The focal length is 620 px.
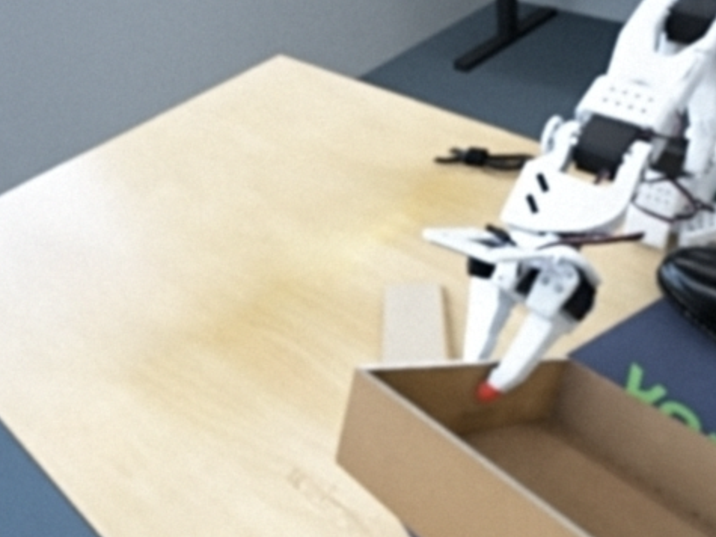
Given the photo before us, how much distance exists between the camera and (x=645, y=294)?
20.20 inches

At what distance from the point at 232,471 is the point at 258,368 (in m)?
0.101

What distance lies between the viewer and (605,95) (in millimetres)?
371

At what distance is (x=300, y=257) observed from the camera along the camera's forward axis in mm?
656

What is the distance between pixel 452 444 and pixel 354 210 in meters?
0.476

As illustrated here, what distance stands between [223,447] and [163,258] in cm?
27.0

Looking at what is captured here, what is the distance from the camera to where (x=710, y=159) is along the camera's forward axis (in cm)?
47.5

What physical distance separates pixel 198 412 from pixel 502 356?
25.2 centimetres

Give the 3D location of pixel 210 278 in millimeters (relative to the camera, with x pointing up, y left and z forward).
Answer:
(-18, 135, 659)

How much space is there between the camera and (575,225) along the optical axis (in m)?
0.345

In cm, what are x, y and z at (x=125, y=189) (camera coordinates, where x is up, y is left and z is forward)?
(8.1, 25.9, 82.6)

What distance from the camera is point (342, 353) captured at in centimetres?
54.0

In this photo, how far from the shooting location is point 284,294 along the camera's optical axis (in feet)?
2.021

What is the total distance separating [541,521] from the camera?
21.0cm

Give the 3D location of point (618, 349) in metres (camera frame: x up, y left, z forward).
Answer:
(-0.067, -0.216, 0.471)

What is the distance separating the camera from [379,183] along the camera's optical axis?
0.731 m
